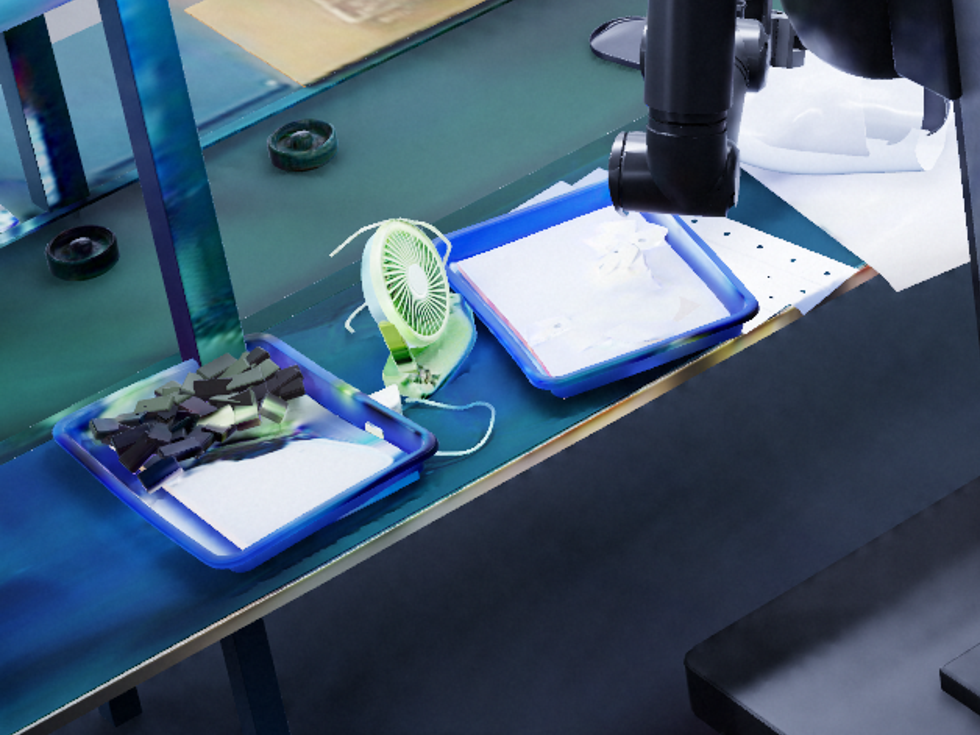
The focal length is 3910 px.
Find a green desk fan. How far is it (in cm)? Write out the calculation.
Position in the image: (409, 309)
Opposite edges: (398, 218), (438, 391)
Span in the image = sqrt((438 - 398)^2 + (391 - 218)^2) = 178 px
Physical span ≈ 18.4 cm
Distance = focal length * physical span / span in the image = 3910 * 18.4 / 178 = 404.2 cm
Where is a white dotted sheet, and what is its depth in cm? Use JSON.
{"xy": [735, 248], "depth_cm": 421.7}
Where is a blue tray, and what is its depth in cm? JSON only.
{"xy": [348, 404], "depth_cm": 400.9}
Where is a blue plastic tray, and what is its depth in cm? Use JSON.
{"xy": [695, 337], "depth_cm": 402.0}
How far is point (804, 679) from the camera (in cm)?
422.2
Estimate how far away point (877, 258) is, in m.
4.167
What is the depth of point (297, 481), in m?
3.911
